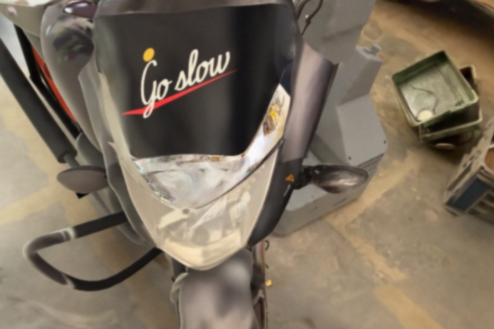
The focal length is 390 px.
width across the green tray at [443, 89]:
1.2 ft
the glossy motorcycle accessory at [314, 176] depth:
2.3 ft
the green tray at [443, 89] depth from viewpoint:
6.9 ft
